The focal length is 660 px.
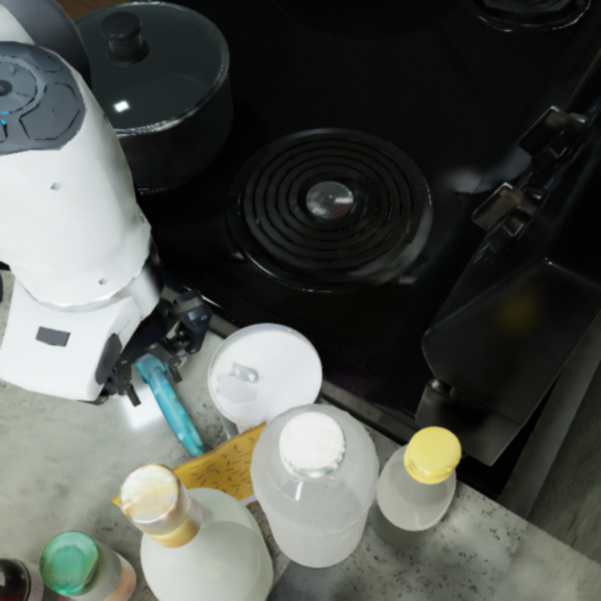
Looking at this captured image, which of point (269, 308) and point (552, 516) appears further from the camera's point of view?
point (269, 308)

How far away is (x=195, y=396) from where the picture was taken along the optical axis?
2.111ft

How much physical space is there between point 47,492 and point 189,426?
13.9cm

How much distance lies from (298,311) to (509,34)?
1.540 ft

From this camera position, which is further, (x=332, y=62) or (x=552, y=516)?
(x=332, y=62)

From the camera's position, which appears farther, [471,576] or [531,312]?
[471,576]

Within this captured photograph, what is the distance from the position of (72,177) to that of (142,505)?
161 millimetres

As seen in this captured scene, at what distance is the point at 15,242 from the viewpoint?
0.35 meters

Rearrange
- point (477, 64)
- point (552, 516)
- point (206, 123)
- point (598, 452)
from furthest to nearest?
point (477, 64), point (206, 123), point (552, 516), point (598, 452)

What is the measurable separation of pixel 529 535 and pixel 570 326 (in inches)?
10.75

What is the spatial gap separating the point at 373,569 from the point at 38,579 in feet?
0.87

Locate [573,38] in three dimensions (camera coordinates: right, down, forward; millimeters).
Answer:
(336, -323, 818)

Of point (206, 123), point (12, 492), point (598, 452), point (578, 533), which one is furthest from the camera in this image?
point (206, 123)

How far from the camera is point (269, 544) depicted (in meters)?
0.57

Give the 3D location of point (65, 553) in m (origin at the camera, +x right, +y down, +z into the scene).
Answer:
(-0.165, 0.177, 0.464)

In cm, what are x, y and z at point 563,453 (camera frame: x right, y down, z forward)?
(23.4, 13.6, 59.0)

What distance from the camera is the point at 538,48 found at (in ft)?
2.66

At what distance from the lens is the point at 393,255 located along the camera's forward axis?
68.3 cm

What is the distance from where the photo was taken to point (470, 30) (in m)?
0.83

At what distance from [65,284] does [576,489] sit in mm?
368

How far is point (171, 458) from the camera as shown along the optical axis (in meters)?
0.61

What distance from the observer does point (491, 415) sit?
0.47 metres

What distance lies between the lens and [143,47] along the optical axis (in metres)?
0.65
